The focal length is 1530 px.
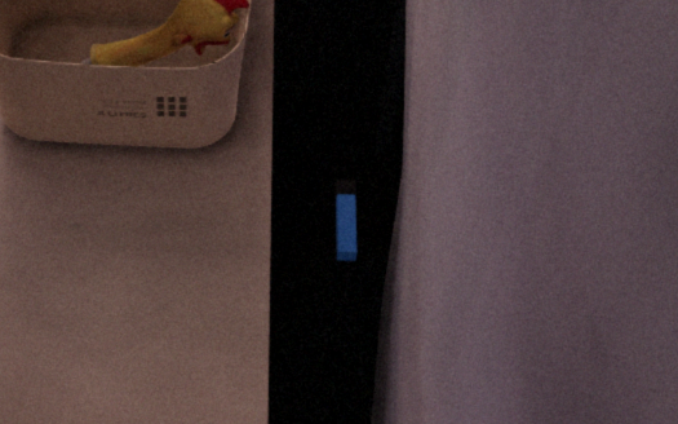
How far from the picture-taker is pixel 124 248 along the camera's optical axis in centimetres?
139.2

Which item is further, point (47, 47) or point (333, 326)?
point (333, 326)

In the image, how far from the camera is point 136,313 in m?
1.36

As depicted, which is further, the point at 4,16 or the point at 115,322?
the point at 4,16

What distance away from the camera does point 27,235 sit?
4.569 feet

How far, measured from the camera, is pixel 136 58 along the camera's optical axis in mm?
1405

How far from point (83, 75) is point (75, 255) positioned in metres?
0.17

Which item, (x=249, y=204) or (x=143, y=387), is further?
(x=249, y=204)

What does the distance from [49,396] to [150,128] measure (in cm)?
26.9

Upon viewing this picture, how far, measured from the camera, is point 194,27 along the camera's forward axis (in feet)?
4.48

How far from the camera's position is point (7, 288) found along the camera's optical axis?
53.61 inches

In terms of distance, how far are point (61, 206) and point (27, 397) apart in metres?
0.20

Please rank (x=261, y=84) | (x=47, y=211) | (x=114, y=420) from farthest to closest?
(x=261, y=84) → (x=47, y=211) → (x=114, y=420)

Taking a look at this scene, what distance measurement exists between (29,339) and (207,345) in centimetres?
15.7

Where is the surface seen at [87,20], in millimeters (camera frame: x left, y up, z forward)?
(251, 191, 1522)

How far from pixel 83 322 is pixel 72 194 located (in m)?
0.14

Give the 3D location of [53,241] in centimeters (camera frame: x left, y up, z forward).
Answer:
(26.1, -2.7, 139.1)

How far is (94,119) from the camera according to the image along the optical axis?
140.1cm

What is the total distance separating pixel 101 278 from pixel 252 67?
0.28 m

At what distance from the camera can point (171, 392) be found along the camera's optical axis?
1.32 m

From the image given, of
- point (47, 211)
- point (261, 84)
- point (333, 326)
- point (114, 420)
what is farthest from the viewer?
point (333, 326)

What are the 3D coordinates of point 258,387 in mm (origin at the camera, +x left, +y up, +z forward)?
(70, -152, 1326)

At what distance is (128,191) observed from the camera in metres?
1.43
